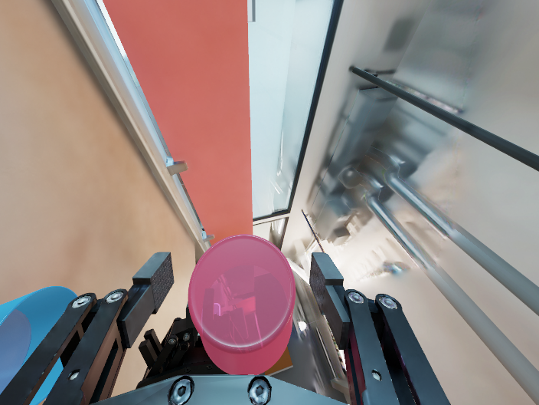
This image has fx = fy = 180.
Question: Give the fingertip-relative position of the surface at column 184, row 371, gripper frame.
[A] 1.8 in to the left, 4.1 in down and 0.8 in forward [B] 1.8 in to the right, 4.1 in up and 0.8 in forward [C] 1.8 in to the left, 4.1 in up and 0.8 in forward [D] 1.8 in to the right, 4.1 in down and 0.8 in forward
Answer: A

Question: Please find the distance between the surface at column 148, row 340 and the gripper's fingertips.
[A] 14.3 in [B] 8.1 in [C] 4.6 in
Answer: C

